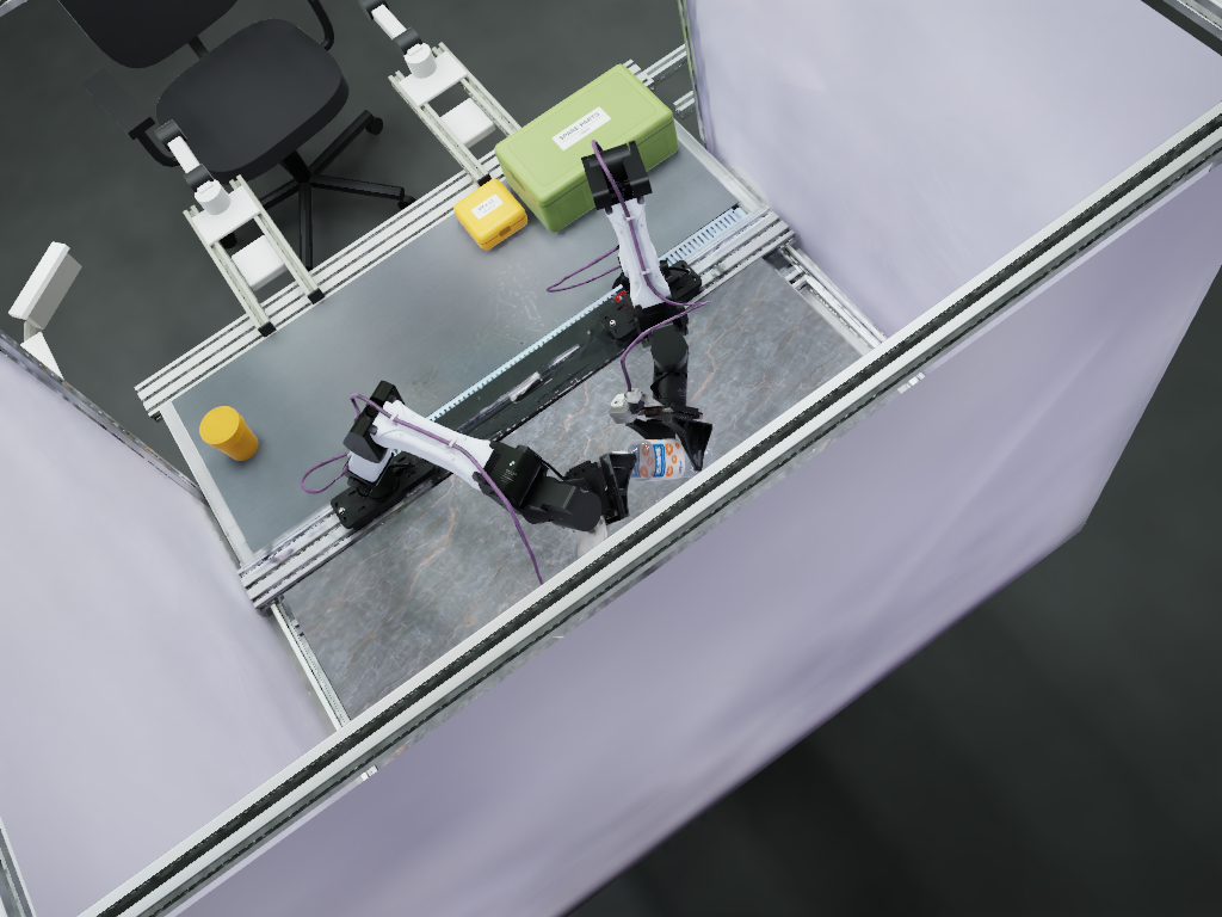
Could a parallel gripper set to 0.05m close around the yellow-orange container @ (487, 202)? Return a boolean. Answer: false
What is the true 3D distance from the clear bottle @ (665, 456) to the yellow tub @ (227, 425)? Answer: 0.86m
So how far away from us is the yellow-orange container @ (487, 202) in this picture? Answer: 2.20m
